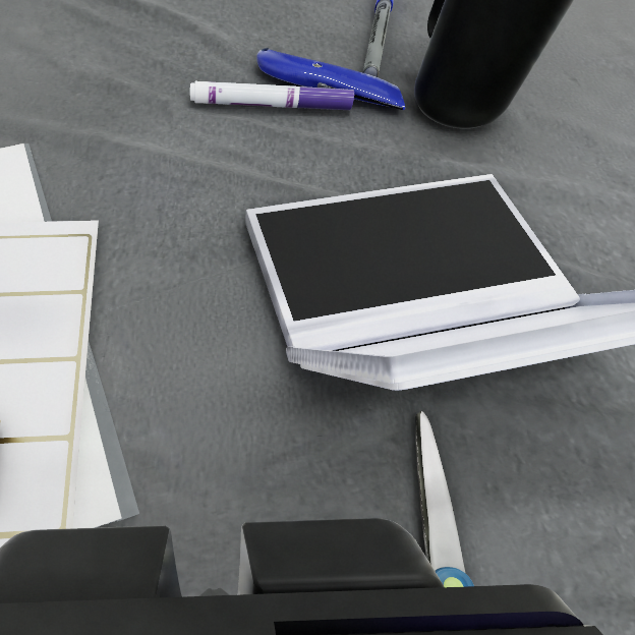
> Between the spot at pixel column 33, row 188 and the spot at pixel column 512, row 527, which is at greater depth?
The spot at pixel column 33, row 188.
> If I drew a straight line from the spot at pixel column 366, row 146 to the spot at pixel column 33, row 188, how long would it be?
265 mm.
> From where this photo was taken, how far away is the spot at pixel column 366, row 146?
405 mm.
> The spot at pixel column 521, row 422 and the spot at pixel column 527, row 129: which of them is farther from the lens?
The spot at pixel column 527, row 129.
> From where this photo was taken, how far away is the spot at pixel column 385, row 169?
392 mm.
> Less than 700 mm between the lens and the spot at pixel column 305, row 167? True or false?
True.
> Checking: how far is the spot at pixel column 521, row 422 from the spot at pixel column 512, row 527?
62 mm.
